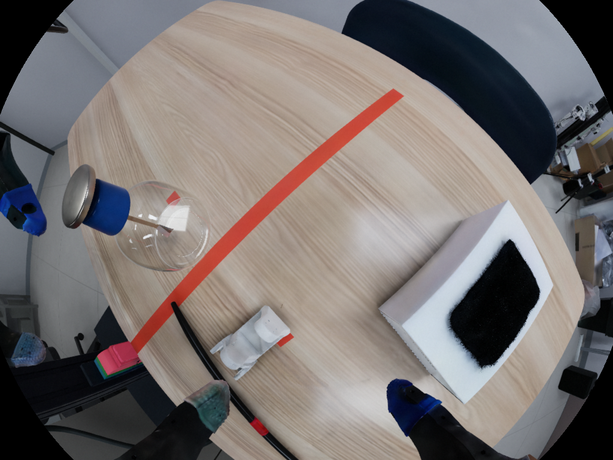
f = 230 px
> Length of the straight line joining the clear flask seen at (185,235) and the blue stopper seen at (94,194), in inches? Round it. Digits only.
4
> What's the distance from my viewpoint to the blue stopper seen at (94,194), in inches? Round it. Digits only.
4
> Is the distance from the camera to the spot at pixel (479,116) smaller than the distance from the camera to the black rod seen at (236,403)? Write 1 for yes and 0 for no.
0
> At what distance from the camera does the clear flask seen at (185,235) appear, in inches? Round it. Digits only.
7
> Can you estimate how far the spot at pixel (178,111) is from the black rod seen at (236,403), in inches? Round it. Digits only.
17
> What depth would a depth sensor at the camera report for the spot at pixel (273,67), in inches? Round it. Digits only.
11
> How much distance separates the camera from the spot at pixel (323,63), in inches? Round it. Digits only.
11
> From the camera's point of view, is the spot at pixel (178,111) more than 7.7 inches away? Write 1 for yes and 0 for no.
1
